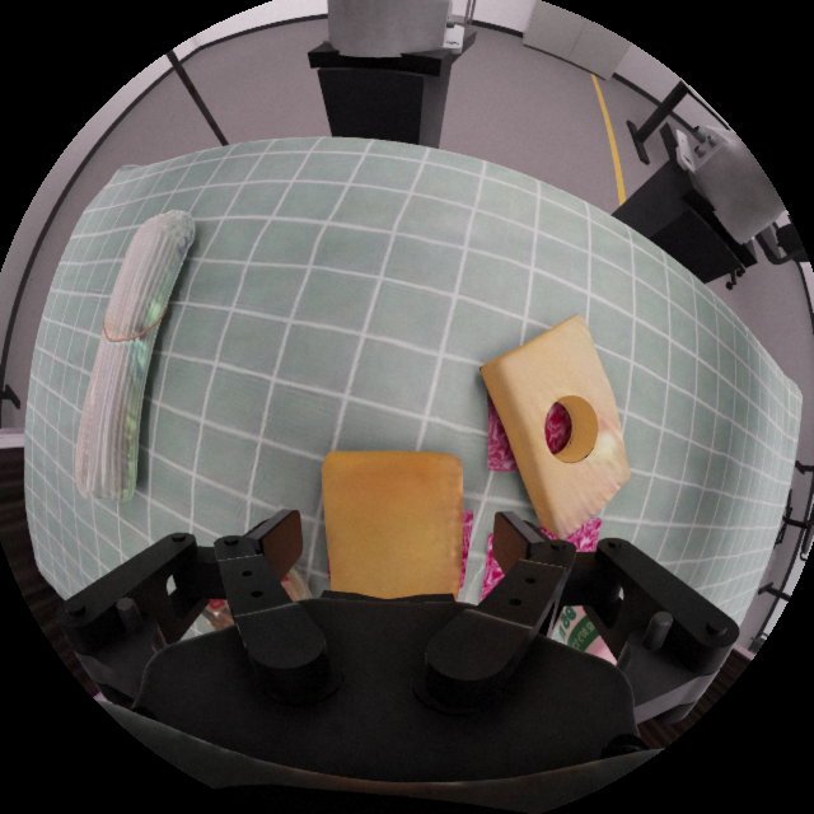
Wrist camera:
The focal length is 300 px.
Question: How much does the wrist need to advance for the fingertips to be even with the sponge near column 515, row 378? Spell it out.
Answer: eleven millimetres

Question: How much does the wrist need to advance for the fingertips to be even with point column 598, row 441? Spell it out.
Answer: nine millimetres

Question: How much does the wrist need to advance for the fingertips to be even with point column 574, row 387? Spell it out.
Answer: ten millimetres

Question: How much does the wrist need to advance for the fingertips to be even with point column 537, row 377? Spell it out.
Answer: ten millimetres

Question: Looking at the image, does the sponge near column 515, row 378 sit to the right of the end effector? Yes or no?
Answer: yes

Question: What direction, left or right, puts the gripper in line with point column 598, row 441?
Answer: right

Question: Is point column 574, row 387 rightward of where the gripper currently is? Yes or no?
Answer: yes

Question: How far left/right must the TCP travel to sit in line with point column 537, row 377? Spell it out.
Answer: right sixty-nine millimetres

